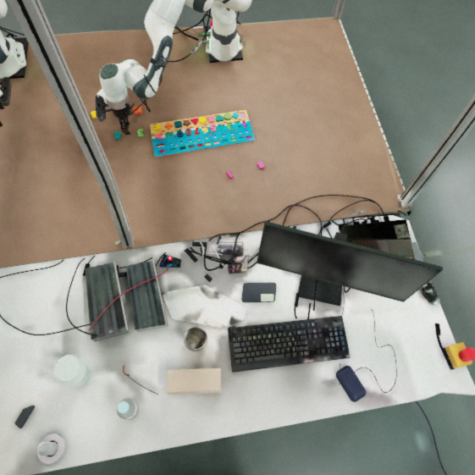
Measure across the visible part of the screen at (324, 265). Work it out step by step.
Physical size: about 53.2 cm
Endpoints: (258, 251), (422, 287)
Size in pixels = sqrt((422 - 258)^2 + (287 - 251)^2) = 168 px
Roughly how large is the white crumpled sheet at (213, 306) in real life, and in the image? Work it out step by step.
Physical size: about 30.8 cm
Endpoints: (163, 297), (246, 312)
Size in pixels = sqrt((246 - 163)^2 + (312 - 297)^2) = 84 px
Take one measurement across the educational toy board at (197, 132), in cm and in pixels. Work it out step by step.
Physical size: about 44.6 cm
Endpoints: (152, 140), (250, 124)
Size in pixels = sqrt((250 - 152)^2 + (140 - 124)^2) = 99 px
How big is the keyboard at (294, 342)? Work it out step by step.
Physical size: about 41.8 cm
Endpoints: (229, 350), (346, 336)
Size in pixels = sqrt((346 - 229)^2 + (350 - 336)^2) = 118 px
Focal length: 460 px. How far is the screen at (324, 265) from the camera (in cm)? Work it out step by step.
Depth = focal length * physical size / size in pixels = 460 * 53.2 / 168 = 145.7 cm
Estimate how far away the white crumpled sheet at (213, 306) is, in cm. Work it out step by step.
Depth = focal length * physical size / size in pixels = 460 * 30.8 / 84 = 168.7 cm
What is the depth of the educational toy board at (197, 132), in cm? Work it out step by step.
Depth = focal length * physical size / size in pixels = 460 * 44.6 / 99 = 207.2 cm
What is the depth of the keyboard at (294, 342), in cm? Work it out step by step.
Depth = focal length * physical size / size in pixels = 460 * 41.8 / 118 = 162.9 cm
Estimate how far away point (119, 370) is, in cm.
155.4
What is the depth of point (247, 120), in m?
2.114
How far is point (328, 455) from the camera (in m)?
2.077
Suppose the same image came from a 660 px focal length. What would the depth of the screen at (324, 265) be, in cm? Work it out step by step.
Depth = focal length * physical size / size in pixels = 660 * 53.2 / 168 = 209.0 cm
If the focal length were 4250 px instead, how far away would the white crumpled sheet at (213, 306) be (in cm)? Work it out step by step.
Depth = focal length * physical size / size in pixels = 4250 * 30.8 / 84 = 1558.3 cm
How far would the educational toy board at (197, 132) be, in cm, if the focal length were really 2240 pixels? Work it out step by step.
Depth = focal length * physical size / size in pixels = 2240 * 44.6 / 99 = 1009.1 cm
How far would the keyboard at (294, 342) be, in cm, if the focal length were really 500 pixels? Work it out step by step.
Depth = focal length * physical size / size in pixels = 500 * 41.8 / 118 = 177.1 cm
